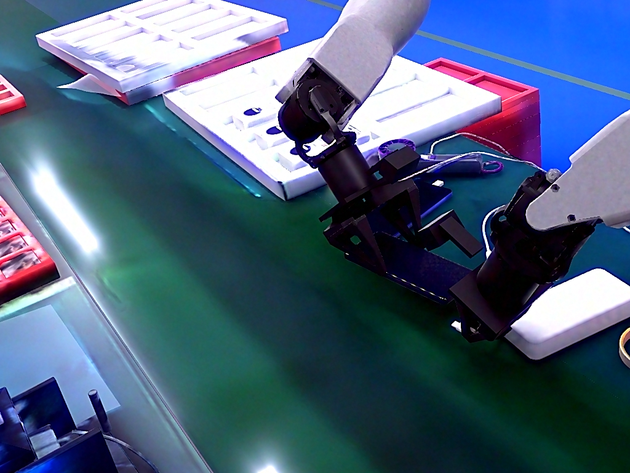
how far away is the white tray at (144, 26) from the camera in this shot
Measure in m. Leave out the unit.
2.10

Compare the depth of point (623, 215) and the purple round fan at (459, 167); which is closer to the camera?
point (623, 215)

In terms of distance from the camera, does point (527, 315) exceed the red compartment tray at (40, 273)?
No

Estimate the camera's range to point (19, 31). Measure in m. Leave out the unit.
2.53

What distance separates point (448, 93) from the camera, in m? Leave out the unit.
1.54

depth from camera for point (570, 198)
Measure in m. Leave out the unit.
0.72

